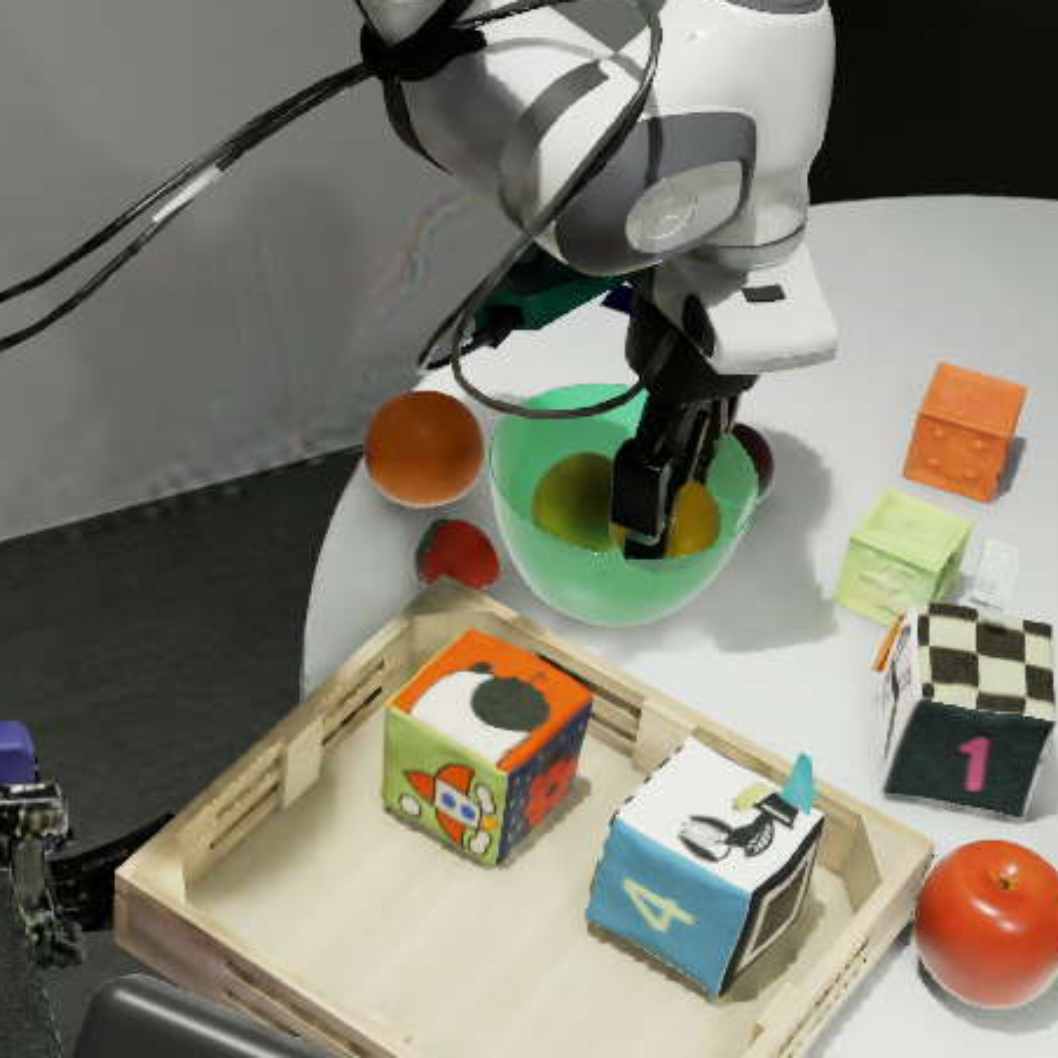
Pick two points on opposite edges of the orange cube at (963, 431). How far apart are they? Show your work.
Real span ~ 7.4 cm
Opposite edges: (945, 491), (980, 375)
Apparent span = sqrt((980 - 945)**2 + (491 - 375)**2) = 121 px
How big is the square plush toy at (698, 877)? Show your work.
Real span ~ 10.3 cm
Opposite edges: (652, 954), (760, 775)
Apparent span = sqrt((760 - 652)**2 + (954 - 775)**2) = 209 px
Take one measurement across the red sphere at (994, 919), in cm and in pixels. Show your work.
Real span ~ 8.0 cm
Opposite edges: (956, 996), (1030, 849)
Apparent span = sqrt((1030 - 956)**2 + (996 - 849)**2) = 165 px
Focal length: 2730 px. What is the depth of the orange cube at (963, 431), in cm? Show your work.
Depth = focal length * real span / apparent span = 2730 * 7.4 / 121 = 167.0 cm
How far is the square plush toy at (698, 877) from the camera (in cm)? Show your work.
Depth = focal length * real span / apparent span = 2730 * 10.3 / 209 = 134.5 cm
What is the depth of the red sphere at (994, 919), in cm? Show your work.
Depth = focal length * real span / apparent span = 2730 * 8.0 / 165 = 132.4 cm
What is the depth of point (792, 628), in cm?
156.0
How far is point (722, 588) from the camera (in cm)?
158.3
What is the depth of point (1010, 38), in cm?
241.6
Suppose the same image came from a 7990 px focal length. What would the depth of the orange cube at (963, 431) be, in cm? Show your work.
Depth = focal length * real span / apparent span = 7990 * 7.4 / 121 = 488.6 cm
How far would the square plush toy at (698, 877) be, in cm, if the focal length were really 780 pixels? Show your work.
Depth = focal length * real span / apparent span = 780 * 10.3 / 209 = 38.4 cm
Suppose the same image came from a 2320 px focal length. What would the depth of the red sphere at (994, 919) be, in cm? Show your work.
Depth = focal length * real span / apparent span = 2320 * 8.0 / 165 = 112.5 cm
